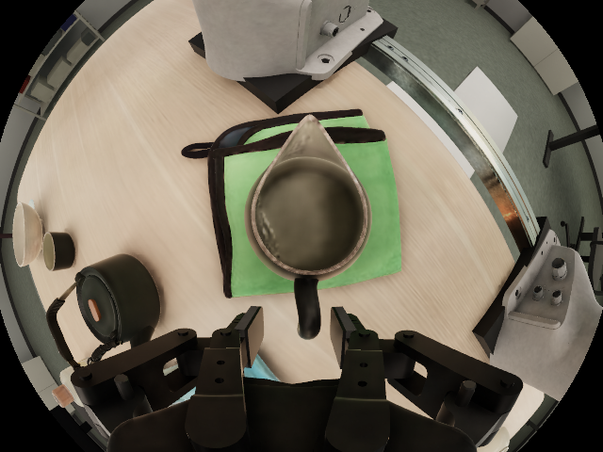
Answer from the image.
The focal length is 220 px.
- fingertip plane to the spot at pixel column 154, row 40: 7.1cm
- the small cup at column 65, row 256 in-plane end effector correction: 32.6cm to the left, then 1.7cm up
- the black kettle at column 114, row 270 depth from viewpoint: 14.1cm
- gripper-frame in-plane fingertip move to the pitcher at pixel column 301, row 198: 0.3cm to the right, then 8.2cm up
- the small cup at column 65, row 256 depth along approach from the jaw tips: 4.7cm
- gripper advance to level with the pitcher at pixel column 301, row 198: 5.1cm
